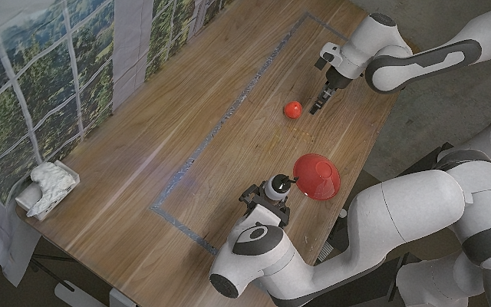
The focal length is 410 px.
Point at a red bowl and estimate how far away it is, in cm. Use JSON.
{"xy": [325, 180], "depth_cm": 127.2}
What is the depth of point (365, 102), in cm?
154.4
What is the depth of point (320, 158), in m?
1.316
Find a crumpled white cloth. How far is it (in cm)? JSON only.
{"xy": [59, 177], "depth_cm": 103.0}
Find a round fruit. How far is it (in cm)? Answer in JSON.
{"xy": [293, 110], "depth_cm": 136.7}
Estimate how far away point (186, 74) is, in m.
1.372
